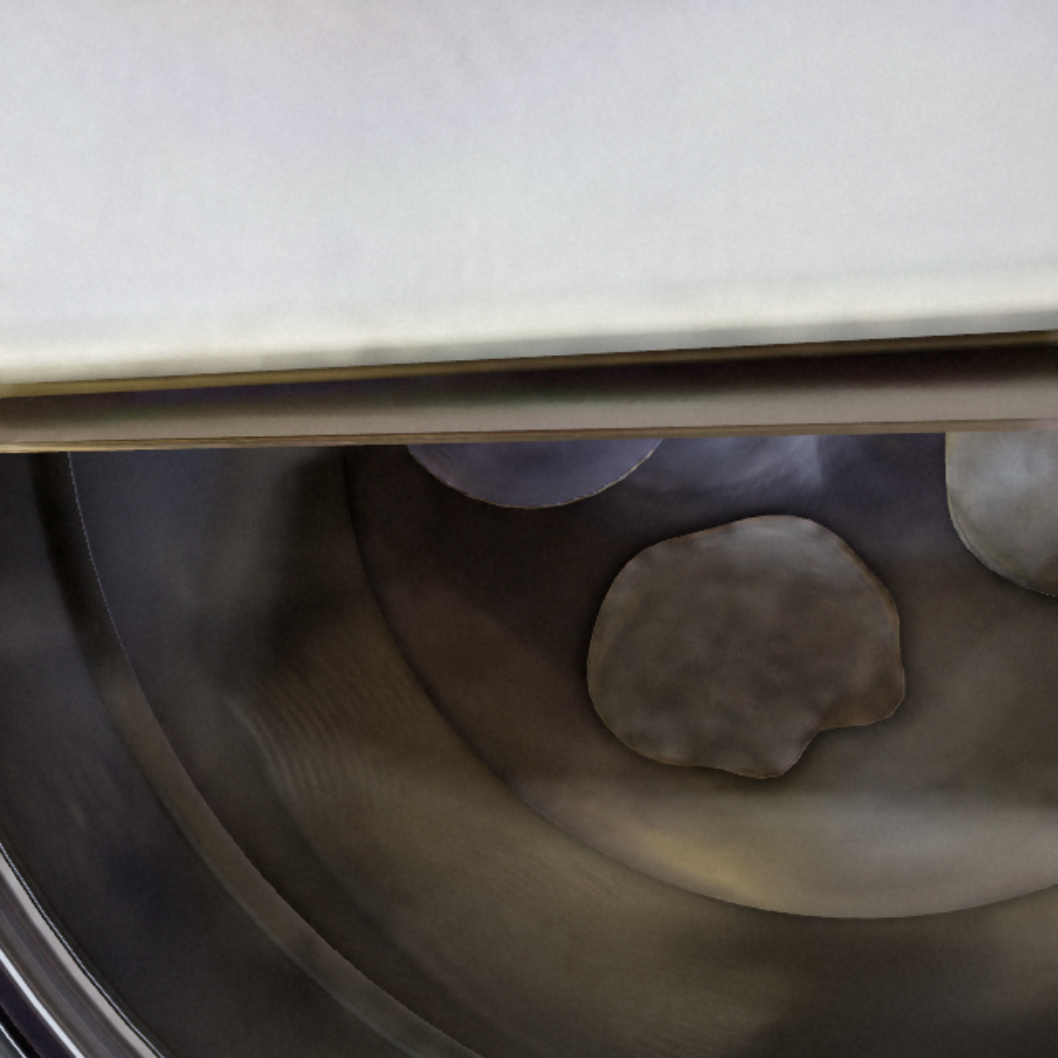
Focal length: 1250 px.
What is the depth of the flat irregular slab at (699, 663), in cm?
55.4
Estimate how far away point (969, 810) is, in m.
0.548
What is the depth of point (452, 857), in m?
0.469
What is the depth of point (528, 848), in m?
0.530
